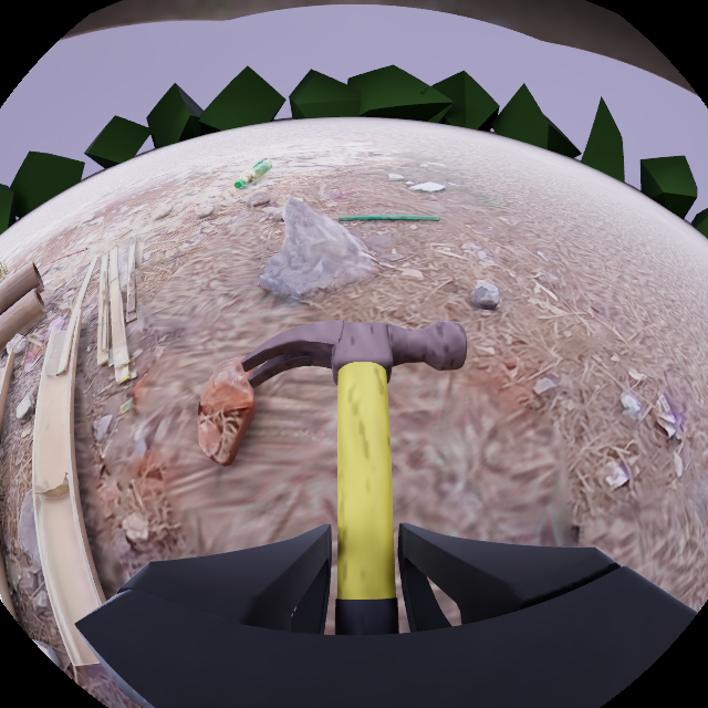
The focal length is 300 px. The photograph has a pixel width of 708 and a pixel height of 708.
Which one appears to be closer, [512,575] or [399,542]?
[512,575]

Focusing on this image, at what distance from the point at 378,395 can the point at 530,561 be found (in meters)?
0.090

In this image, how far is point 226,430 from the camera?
0.240 m

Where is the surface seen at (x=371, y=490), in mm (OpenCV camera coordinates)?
(6, 46, 92)

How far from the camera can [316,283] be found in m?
0.404

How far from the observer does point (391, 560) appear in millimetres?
78

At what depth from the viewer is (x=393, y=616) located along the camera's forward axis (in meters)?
0.064

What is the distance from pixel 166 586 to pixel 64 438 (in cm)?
40.3

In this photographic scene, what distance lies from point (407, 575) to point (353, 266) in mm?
407

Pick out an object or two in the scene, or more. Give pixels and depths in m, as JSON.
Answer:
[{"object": "green straw", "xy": [422, 218], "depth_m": 0.608}, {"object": "hammer", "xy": [364, 580], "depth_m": 0.072}, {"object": "brown bamboo pole", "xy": [22, 321], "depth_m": 0.353}, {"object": "long pale strip", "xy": [116, 320], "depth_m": 0.371}, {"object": "pale bamboo half pole", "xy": [59, 434], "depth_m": 0.234}]

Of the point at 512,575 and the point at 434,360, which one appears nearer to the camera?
the point at 512,575

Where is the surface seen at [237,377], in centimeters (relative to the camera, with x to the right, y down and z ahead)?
(-11.4, 2.3, 27.4)

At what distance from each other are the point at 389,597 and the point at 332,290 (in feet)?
1.270

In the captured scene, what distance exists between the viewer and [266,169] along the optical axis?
35.88 inches

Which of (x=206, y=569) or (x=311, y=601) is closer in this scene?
(x=206, y=569)

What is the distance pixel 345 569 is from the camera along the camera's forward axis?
0.075 meters

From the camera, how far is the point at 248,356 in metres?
0.130

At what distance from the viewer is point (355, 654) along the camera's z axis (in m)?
0.018
